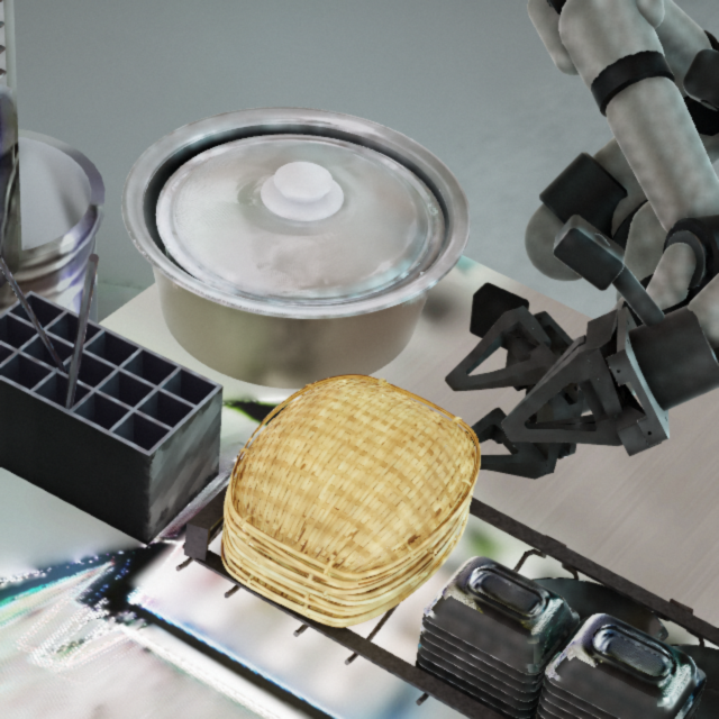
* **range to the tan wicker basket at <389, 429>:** 1.4 m
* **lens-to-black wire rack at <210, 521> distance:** 1.4 m
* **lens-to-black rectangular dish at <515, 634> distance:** 1.3 m
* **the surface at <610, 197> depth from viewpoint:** 1.8 m
